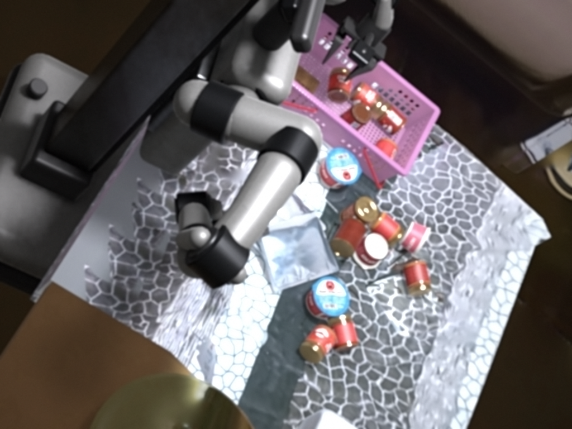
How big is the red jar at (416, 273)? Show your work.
Physical size ≈ 5.0 cm
Edges: (413, 262), (419, 285)
Size in pixels = sqrt((419 - 413)^2 + (285 - 262)^2) = 24 px
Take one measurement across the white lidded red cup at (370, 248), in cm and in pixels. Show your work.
Physical size ≈ 7.3 cm
Edges: (359, 264), (381, 236)
Size in pixels = sqrt((381 - 359)^2 + (264 - 236)^2) = 36 px
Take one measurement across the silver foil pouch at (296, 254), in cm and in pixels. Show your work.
Physical size ≈ 13.1 cm
Edges: (285, 219), (306, 281)
Size in pixels = sqrt((306 - 285)^2 + (281 - 219)^2) = 65 px
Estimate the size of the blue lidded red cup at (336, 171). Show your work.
Physical size ≈ 8.5 cm
Edges: (325, 184), (353, 155)
Size in pixels = sqrt((353 - 325)^2 + (184 - 155)^2) = 40 px
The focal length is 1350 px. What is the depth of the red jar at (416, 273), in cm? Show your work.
Distance from the camera = focal length * physical size / size in pixels = 1350 * 5.0 / 24 = 281.2 cm
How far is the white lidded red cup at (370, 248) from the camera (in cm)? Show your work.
Distance from the camera = focal length * physical size / size in pixels = 1350 * 7.3 / 36 = 273.8 cm
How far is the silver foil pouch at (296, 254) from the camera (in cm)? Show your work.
Distance from the camera = focal length * physical size / size in pixels = 1350 * 13.1 / 65 = 272.1 cm
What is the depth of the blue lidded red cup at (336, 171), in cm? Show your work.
Distance from the camera = focal length * physical size / size in pixels = 1350 * 8.5 / 40 = 286.9 cm
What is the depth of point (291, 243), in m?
2.655
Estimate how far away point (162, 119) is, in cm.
246.8
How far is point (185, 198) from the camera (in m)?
2.358
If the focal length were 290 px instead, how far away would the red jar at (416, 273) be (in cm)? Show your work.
Distance from the camera = focal length * physical size / size in pixels = 290 * 5.0 / 24 = 60.4 cm
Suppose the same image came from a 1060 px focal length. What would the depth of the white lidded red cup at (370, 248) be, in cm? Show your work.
Distance from the camera = focal length * physical size / size in pixels = 1060 * 7.3 / 36 = 214.9 cm
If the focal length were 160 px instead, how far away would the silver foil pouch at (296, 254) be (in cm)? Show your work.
Distance from the camera = focal length * physical size / size in pixels = 160 * 13.1 / 65 = 32.2 cm
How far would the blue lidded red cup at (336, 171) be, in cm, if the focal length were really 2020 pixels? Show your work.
Distance from the camera = focal length * physical size / size in pixels = 2020 * 8.5 / 40 = 429.2 cm
